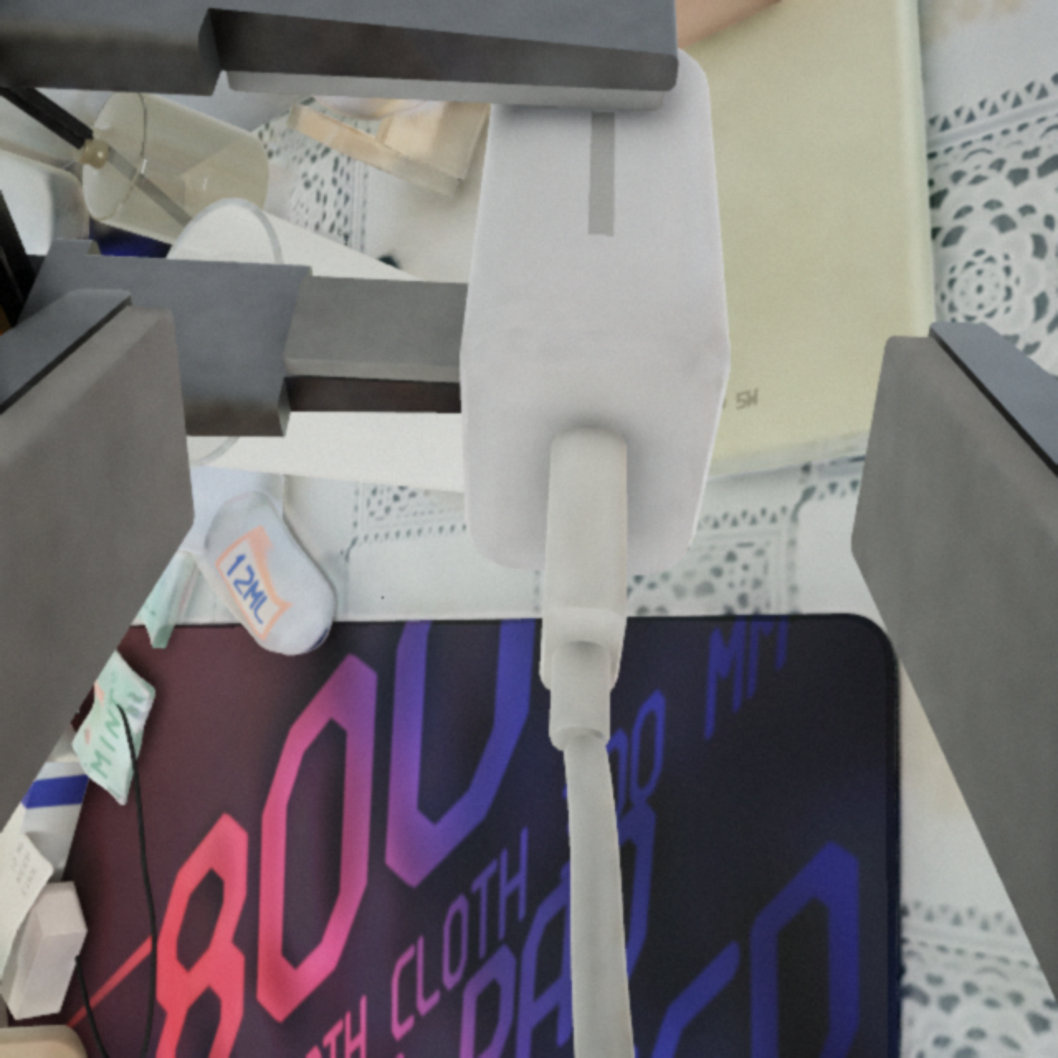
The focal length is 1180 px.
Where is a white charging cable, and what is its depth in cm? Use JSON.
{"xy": [592, 862], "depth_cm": 8.8}
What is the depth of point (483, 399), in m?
0.12
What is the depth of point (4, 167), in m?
0.57
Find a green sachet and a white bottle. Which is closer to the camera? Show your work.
Green sachet: at (119, 686), depth ≈ 59.7 cm
White bottle: at (300, 612), depth ≈ 47.8 cm
Comparison: 47.8 < 59.7
Answer: white bottle
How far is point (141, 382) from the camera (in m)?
0.08
